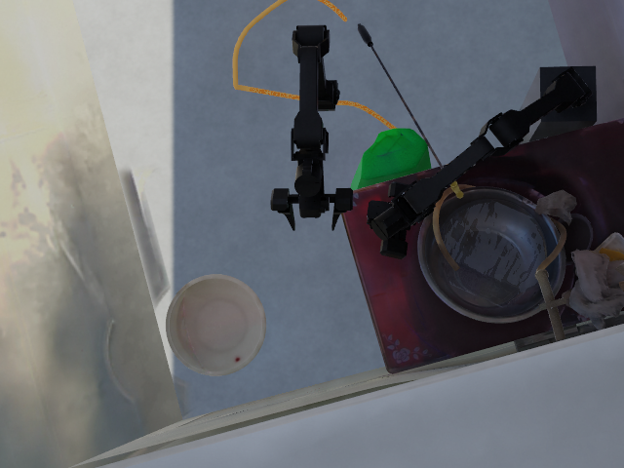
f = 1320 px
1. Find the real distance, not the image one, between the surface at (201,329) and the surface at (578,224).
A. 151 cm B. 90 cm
A. 151 cm
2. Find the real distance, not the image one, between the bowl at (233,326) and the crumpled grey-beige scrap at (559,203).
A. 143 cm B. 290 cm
A. 143 cm
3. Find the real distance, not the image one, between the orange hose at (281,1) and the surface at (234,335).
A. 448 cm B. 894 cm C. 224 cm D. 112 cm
D. 112 cm
